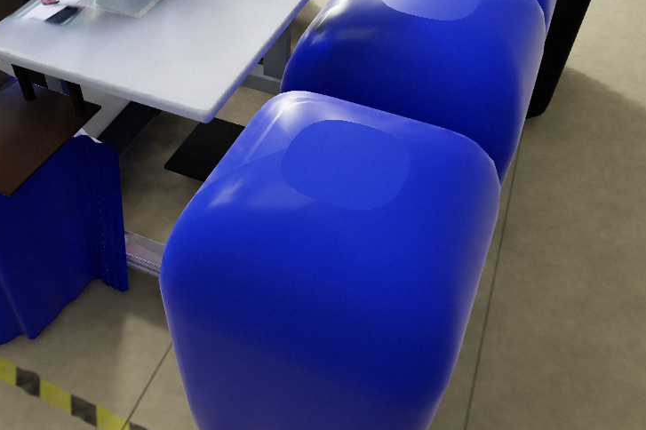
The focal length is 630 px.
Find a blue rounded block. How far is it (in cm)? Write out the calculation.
Position in the image: (330, 270)
Opposite edges: (165, 244), (465, 329)
Size in pixels = sqrt((465 - 165)^2 + (329 - 244)^2) = 312 px
Physical size: about 48.1 cm
Distance = focal length * physical size / size in pixels = 630 * 48.1 / 312 = 97.1 cm
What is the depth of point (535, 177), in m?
2.21
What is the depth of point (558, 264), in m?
1.95
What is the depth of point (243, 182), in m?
1.01
